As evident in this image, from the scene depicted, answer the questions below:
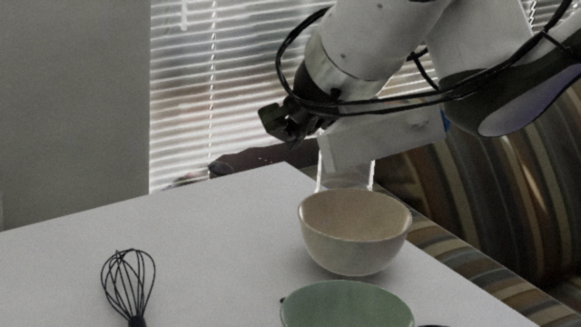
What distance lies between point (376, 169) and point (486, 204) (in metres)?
0.188

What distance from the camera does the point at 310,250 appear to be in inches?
56.50

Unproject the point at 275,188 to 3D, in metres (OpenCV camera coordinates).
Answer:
(-0.022, 0.037, 1.674)

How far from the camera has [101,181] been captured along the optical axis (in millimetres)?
2053

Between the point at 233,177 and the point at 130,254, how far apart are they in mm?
278

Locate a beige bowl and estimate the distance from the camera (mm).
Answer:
[366, 222], 1522 mm

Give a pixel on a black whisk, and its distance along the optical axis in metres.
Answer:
(134, 321), 1.280 metres

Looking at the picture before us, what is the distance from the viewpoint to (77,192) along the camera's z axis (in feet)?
6.668

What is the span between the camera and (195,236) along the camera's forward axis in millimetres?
1526

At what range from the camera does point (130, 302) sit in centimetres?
136.8

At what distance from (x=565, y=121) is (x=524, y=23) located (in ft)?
3.277

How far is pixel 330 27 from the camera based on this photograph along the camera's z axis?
1036 mm

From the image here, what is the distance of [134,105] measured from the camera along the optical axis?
2033mm

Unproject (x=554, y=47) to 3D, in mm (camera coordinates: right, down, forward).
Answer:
(226, -99, 957)

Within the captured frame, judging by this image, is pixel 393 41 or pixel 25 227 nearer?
pixel 393 41

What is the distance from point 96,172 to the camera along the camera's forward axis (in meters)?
2.040

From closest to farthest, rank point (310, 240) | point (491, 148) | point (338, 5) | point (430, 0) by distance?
point (430, 0) → point (338, 5) → point (310, 240) → point (491, 148)

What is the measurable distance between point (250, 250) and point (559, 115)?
0.732 m

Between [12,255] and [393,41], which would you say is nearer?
[393,41]
